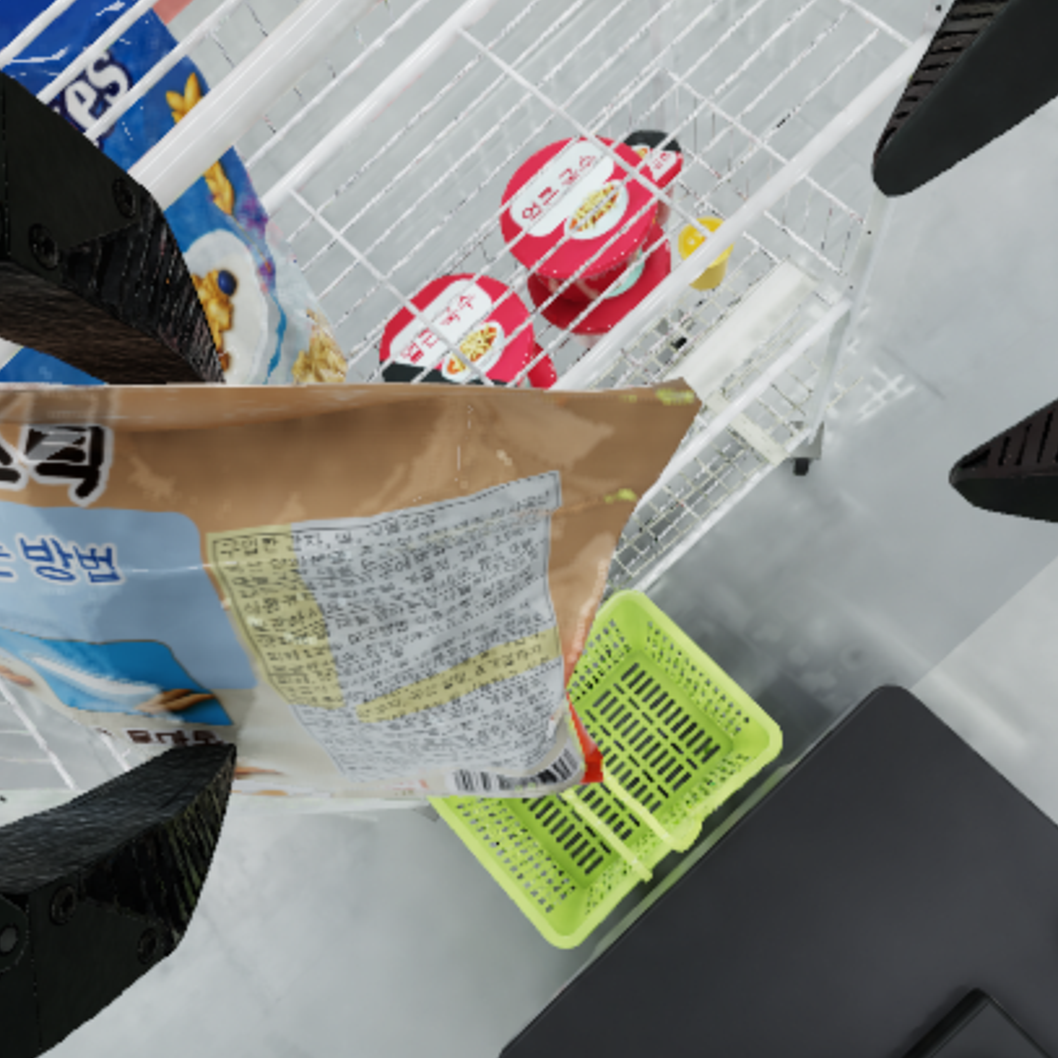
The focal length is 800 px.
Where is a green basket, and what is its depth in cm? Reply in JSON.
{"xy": [588, 887], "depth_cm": 105.0}
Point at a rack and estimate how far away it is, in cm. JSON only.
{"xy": [757, 310], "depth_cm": 75.0}
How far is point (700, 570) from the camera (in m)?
1.106
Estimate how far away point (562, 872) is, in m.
1.053
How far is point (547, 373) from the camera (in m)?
0.711
